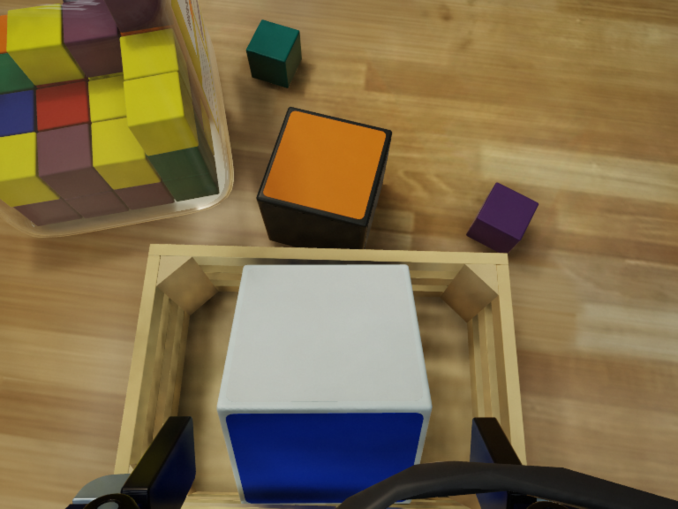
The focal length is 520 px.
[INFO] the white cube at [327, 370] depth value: 0.179 m.
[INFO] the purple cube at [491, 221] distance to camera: 0.272 m.
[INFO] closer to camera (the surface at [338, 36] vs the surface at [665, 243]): The surface at [665, 243].
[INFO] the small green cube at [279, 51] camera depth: 0.307 m.
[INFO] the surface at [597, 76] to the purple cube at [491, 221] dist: 0.146 m.
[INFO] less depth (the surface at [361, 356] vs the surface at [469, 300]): The surface at [361, 356].
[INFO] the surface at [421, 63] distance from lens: 0.337 m.
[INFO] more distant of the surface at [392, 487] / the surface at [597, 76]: The surface at [597, 76].
